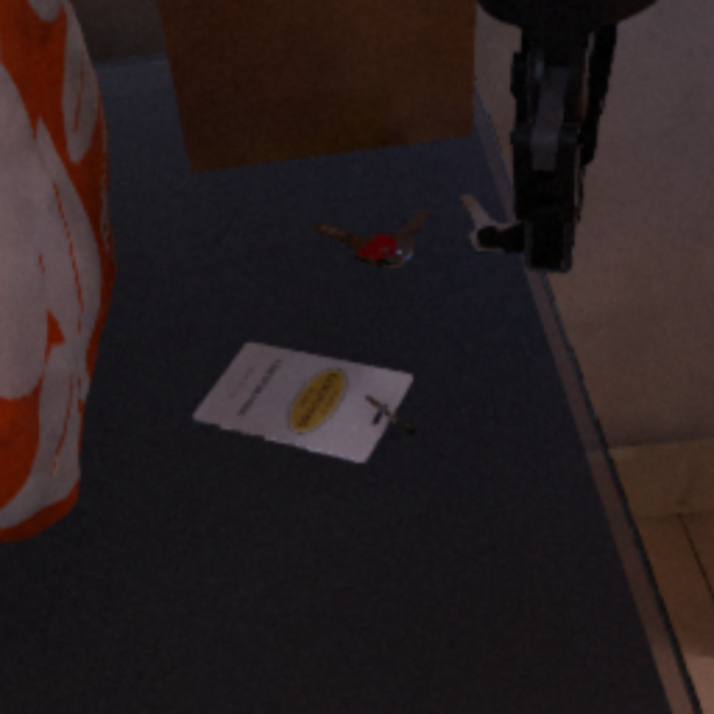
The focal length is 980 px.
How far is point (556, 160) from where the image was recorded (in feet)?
1.301

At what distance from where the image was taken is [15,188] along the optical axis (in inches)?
14.28

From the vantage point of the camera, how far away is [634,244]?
2.894ft

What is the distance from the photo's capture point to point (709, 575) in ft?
3.504

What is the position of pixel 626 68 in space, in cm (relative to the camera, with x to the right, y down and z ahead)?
(19.7, -21.5, 76.7)

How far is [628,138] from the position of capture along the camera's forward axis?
809 millimetres

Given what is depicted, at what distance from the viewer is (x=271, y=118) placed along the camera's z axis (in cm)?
56.3

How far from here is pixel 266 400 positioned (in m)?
0.432

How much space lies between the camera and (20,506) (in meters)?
0.350

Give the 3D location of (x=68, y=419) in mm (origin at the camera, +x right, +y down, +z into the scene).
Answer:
(-119, 26, 387)

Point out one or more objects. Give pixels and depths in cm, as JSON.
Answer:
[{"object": "white card", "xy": [297, 416], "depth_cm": 42.2}]
